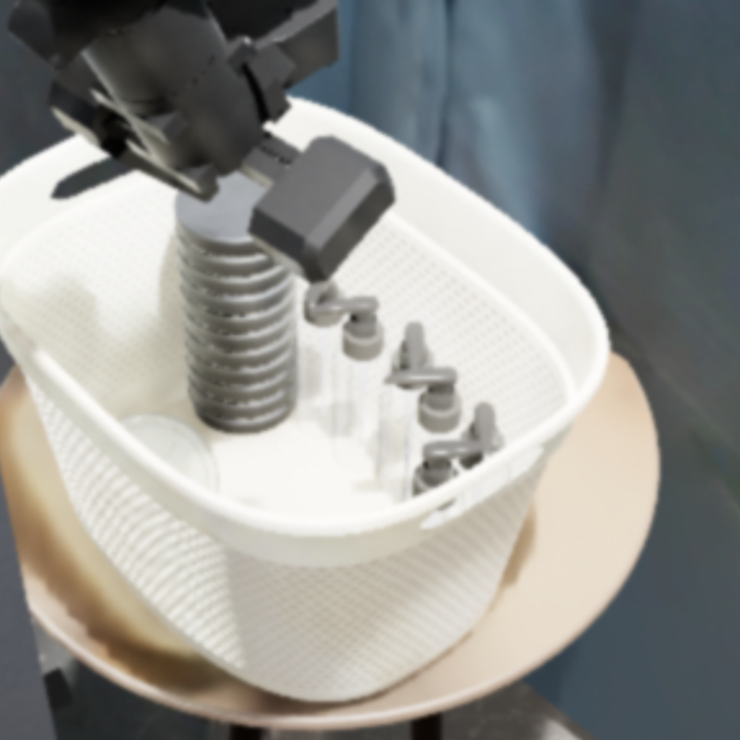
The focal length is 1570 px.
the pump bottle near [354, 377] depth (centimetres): 101
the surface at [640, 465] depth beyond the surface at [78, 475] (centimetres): 15
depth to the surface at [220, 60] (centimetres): 70
